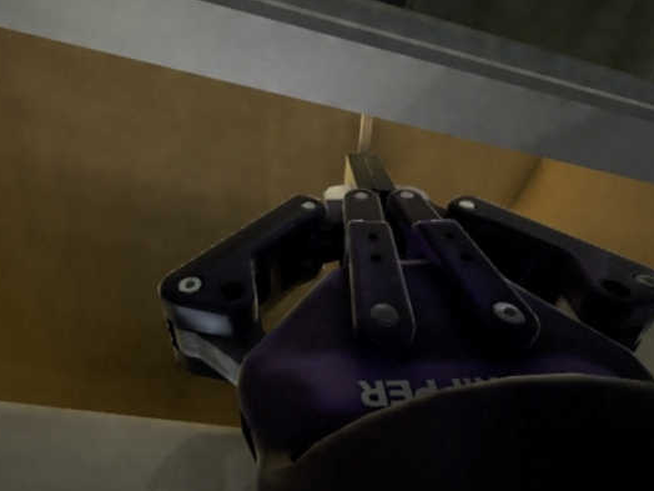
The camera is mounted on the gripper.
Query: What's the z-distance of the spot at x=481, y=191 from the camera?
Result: The camera is 223 millimetres from the spot at x=481, y=191.
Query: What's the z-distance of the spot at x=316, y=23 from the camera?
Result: The camera is 66 millimetres from the spot at x=316, y=23.
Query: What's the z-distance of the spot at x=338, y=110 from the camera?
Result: The camera is 188 millimetres from the spot at x=338, y=110.
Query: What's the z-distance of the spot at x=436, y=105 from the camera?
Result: The camera is 75 millimetres from the spot at x=436, y=105.
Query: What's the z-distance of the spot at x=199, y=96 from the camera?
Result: The camera is 178 millimetres from the spot at x=199, y=96.
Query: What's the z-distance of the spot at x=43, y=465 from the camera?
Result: The camera is 98 millimetres from the spot at x=43, y=465.
